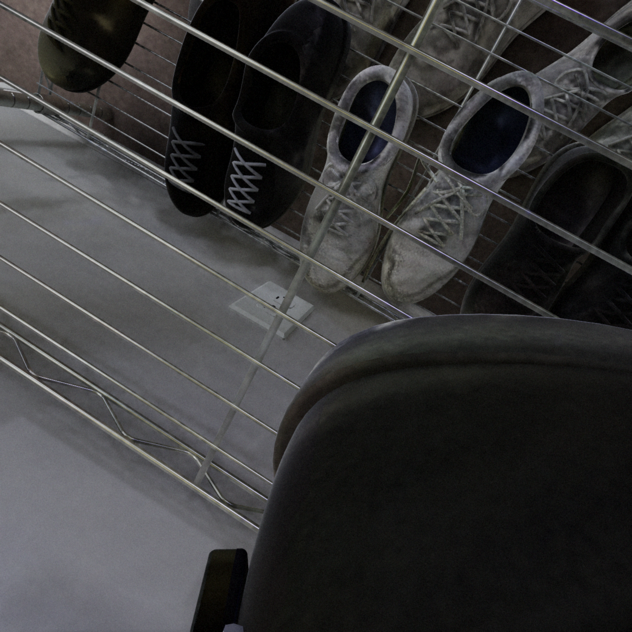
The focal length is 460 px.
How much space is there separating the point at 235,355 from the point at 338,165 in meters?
0.24

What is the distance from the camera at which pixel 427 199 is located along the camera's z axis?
1.731ft

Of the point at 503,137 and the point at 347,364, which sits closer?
the point at 347,364

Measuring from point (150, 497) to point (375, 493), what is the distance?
0.844 ft

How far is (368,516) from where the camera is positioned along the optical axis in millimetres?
75

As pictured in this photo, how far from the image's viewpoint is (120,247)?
1.810 feet

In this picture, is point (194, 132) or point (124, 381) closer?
point (124, 381)

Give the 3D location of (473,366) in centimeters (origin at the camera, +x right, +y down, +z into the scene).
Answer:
(3.5, 1.1, 10.3)

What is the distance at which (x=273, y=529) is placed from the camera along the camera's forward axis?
3.38 inches

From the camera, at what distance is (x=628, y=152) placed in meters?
0.58

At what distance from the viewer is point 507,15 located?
0.56m

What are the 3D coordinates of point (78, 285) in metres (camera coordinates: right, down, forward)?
(-0.230, -0.030, 0.452)

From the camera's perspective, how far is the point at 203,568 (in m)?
0.27

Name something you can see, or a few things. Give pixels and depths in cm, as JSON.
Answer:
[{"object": "wire shoe rack", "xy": [43, 103], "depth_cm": 22.2}]

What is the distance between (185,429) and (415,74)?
577 millimetres

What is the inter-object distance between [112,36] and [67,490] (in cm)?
58.3

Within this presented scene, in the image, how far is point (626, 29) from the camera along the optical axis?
22.80 inches
